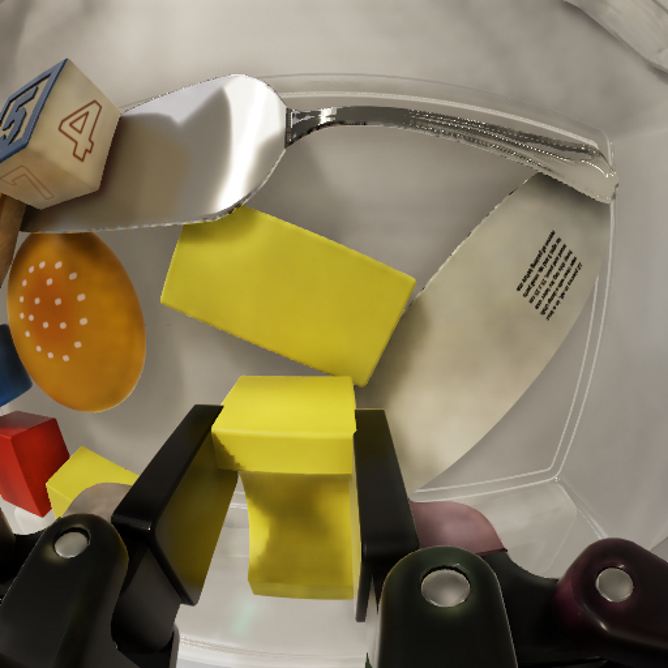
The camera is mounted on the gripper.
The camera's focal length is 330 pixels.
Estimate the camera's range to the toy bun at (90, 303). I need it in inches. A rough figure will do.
3 inches

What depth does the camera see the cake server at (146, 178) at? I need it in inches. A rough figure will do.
3 inches

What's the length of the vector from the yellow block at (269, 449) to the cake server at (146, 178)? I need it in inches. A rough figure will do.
3 inches

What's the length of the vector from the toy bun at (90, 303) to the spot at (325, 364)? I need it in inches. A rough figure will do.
3 inches

